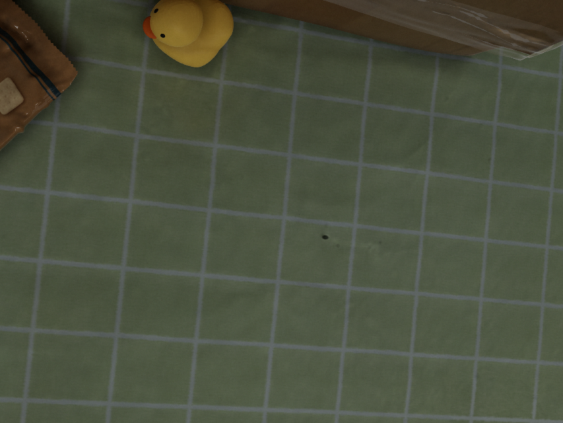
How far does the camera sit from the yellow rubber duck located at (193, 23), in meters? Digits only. 0.484
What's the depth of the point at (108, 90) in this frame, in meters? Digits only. 0.507
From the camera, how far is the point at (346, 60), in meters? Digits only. 0.555
